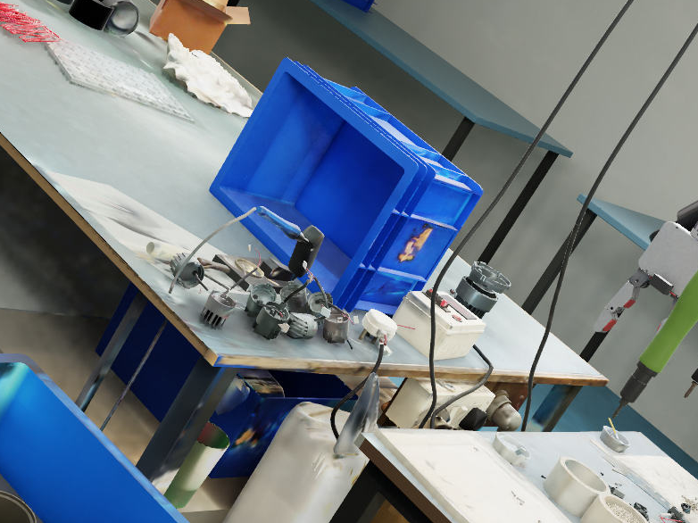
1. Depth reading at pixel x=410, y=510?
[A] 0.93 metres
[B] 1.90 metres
B
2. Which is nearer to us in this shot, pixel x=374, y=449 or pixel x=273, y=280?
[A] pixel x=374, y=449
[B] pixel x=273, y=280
A
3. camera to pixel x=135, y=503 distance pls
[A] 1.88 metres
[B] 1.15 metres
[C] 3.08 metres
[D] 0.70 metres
A
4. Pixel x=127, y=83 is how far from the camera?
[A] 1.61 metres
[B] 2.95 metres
B
